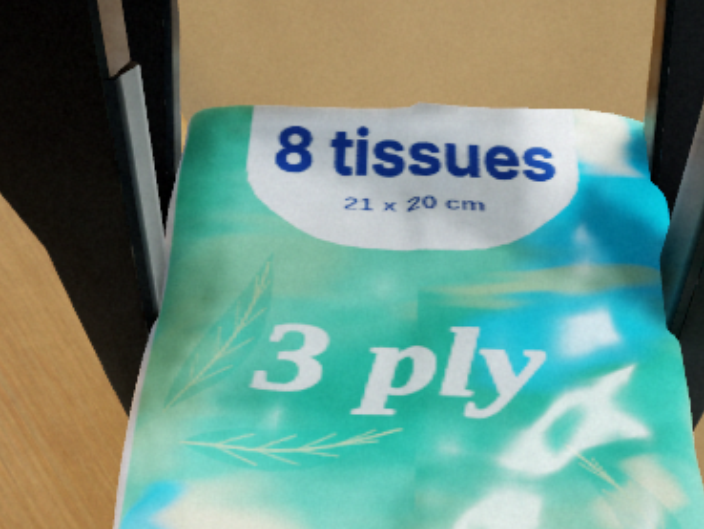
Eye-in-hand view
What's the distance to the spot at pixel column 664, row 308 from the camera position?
It's 15.6 cm away.

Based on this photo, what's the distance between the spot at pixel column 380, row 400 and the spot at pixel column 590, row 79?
approx 38.3 cm

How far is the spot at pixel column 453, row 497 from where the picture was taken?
13.6 cm from the camera.

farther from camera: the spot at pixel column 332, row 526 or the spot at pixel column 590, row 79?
The spot at pixel column 590, row 79, it's more distant.

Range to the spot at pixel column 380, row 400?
I'd estimate 14.5 cm.

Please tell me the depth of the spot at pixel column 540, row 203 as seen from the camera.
Its depth is about 16.5 cm.

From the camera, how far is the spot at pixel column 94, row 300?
The camera is 15.3 cm from the spot at pixel column 94, row 300.

